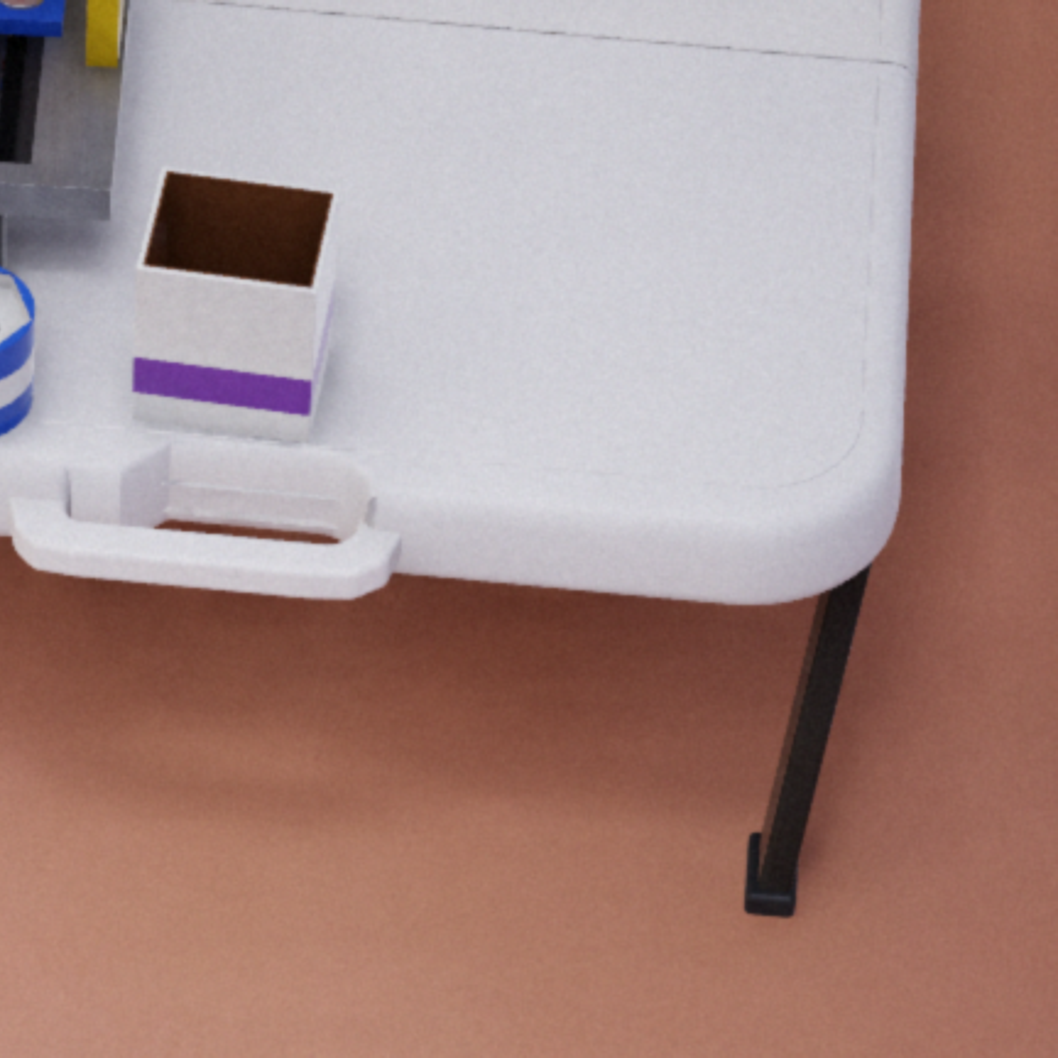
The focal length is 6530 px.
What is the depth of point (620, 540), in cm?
238.5
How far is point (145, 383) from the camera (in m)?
2.392
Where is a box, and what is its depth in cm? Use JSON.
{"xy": [263, 246], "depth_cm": 240.6}
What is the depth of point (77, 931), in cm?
252.5
